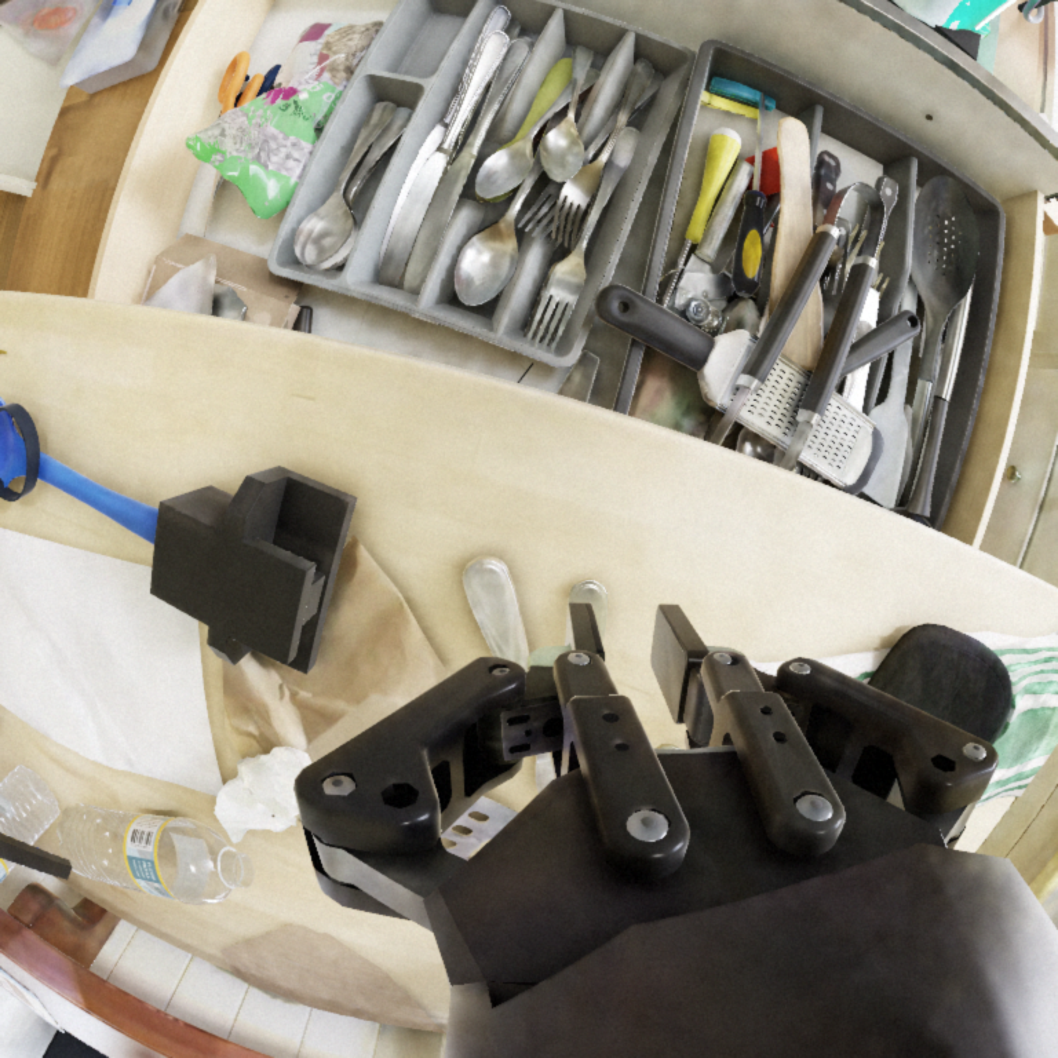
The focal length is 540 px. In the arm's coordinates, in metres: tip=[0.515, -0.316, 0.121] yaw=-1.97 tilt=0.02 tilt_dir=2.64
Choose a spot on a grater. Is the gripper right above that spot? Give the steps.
Grater: pixel (648, 324)
Where the gripper would land: (591, 543)
Gap right in the image ≈ 0.045 m
Gap up in the image ≈ 0.120 m
Image right, in the arm's axes = (cos(yaw), sin(yaw)) = (cos(-1.97), sin(-1.97)) = (-0.389, -0.921)
Image up, in the arm's axes = (-sin(yaw), cos(yaw)) = (0.921, -0.389)
Move = gap right · image right + gap up · image up = 0.045 · (-0.389, -0.921) + 0.120 · (0.921, -0.389) = (0.093, -0.088) m
Goal = tip + move = (0.515, -0.316) + (0.093, -0.088) = (0.608, -0.404) m
Distance to move = √(0.093² + (-0.088)²) = 0.128 m
Lined up (within 0.02 m)? 0.128 ≥ 0.02, so no
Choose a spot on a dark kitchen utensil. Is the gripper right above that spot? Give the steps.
Dark kitchen utensil: pixel (923, 486)
Where the gripper would land: (591, 543)
Gap right in the image ≈ 0.313 m
Gap up in the image ≈ 0.021 m
Image right, in the arm's axes = (cos(yaw), sin(yaw)) = (cos(-1.97), sin(-1.97)) = (-0.389, -0.921)
Image up, in the arm's axes = (-sin(yaw), cos(yaw)) = (0.921, -0.389)
Move = gap right · image right + gap up · image up = 0.313 · (-0.389, -0.921) + 0.021 · (0.921, -0.389) = (-0.102, -0.296) m
Goal = tip + move = (0.515, -0.316) + (-0.102, -0.296) = (0.413, -0.612) m
Distance to move = √((-0.102)² + (-0.296)²) = 0.313 m
Lined up (within 0.02 m)? 0.313 ≥ 0.02, so no
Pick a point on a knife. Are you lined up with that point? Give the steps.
Knife: pixel (411, 211)
Where the gripper would land: (591, 543)
Gap right in the image ≈ -0.133 m
Gap up in the image ≈ 0.212 m
Image right, in the arm's axes = (cos(yaw), sin(yaw)) = (cos(-1.97), sin(-1.97)) = (-0.389, -0.921)
Image up, in the arm's axes = (-sin(yaw), cos(yaw)) = (0.921, -0.389)
Move = gap right · image right + gap up · image up = -0.133 · (-0.389, -0.921) + 0.212 · (0.921, -0.389) = (0.247, 0.040) m
Goal = tip + move = (0.515, -0.316) + (0.247, 0.040) = (0.762, -0.276) m
Distance to move = √(0.247² + 0.040²) = 0.250 m
Lined up (within 0.02 m)? 0.250 ≥ 0.02, so no
